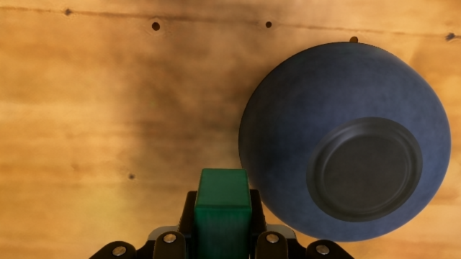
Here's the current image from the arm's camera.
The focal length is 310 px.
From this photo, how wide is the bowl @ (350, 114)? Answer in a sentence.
Edge to edge, the bowl @ (350, 114) spans about 6.0in.
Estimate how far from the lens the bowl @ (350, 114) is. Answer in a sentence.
The distance between the lens and the bowl @ (350, 114) is 7.9in.
